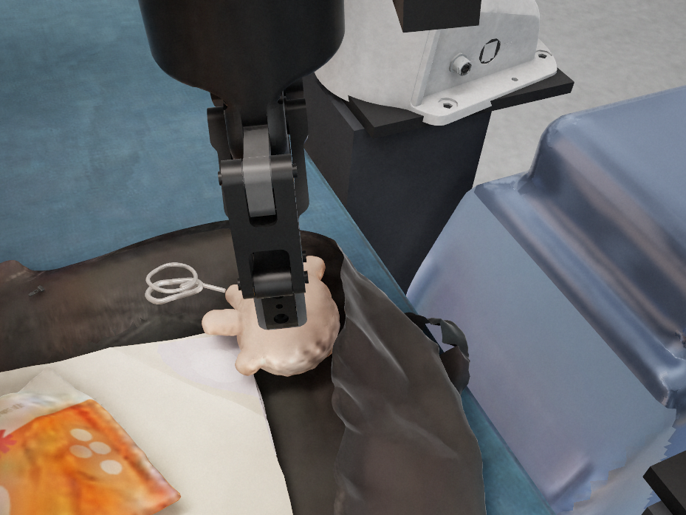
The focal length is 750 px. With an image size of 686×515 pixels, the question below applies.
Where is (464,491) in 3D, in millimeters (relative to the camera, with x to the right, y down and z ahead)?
(60, 115, 368)

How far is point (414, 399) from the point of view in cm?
39.8

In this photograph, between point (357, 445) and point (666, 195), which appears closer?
point (357, 445)

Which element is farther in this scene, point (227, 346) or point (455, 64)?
point (455, 64)

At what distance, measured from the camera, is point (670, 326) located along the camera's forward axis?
536 millimetres

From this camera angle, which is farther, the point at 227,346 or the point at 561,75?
the point at 561,75

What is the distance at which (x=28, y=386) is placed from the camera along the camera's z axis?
39.0cm

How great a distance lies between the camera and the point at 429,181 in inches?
27.95

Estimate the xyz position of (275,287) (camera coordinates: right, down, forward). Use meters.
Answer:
(-0.026, 0.011, 0.282)

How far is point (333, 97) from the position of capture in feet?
2.153

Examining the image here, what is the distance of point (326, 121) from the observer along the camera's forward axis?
0.675 metres

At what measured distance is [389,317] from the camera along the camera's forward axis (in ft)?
1.406

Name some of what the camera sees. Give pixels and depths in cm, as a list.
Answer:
- beige plush keychain (298,341): 39.5 cm

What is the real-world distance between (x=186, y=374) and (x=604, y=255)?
340 millimetres

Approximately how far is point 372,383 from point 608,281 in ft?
0.926

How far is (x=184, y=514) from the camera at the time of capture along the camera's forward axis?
365 mm

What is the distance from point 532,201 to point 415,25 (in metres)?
0.417

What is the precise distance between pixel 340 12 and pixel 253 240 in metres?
0.088
